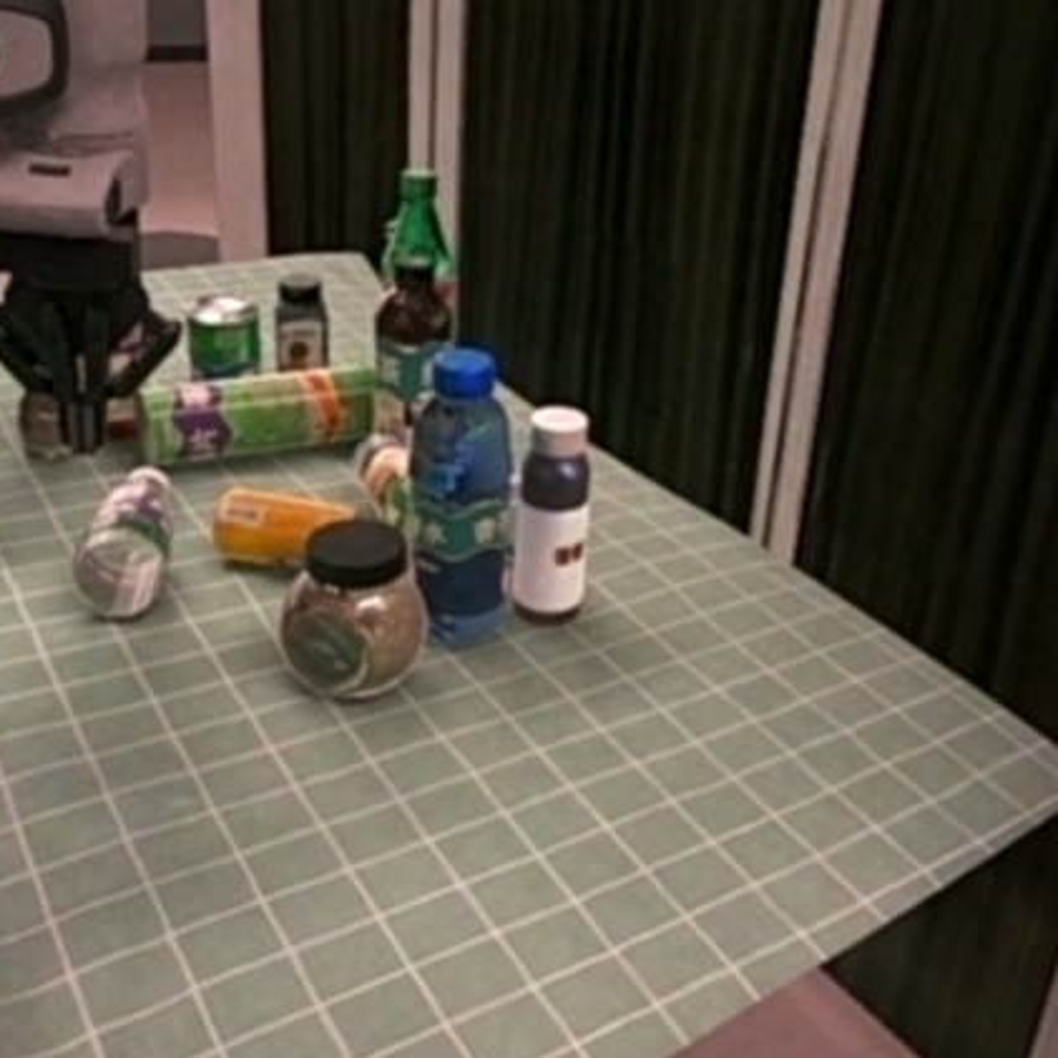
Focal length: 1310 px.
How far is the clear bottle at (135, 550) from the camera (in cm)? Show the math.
Physical size ≈ 6.3 cm
Edge pixels: (85, 528), (167, 564)
Size in the image = √((167 - 85)² + (564 - 528)²) = 90 px
Depth = focal length · physical size / size in the image = 1310 · 6.3 / 90 = 91.7 cm
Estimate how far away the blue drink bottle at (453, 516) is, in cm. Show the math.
Physical size ≈ 6.6 cm
Edge pixels: (409, 516), (509, 516)
Size in the image = 509 - 409 = 100 px
Depth = focal length · physical size / size in the image = 1310 · 6.6 / 100 = 86.5 cm
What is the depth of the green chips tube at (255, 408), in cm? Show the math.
Physical size ≈ 6.1 cm
Edge pixels: (251, 377), (261, 449)
Size in the image = √((261 - 251)² + (449 - 377)²) = 73 px
Depth = focal length · physical size / size in the image = 1310 · 6.1 / 73 = 109.5 cm
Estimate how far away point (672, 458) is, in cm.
156.9
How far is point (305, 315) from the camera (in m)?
1.166
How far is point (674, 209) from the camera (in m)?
1.457
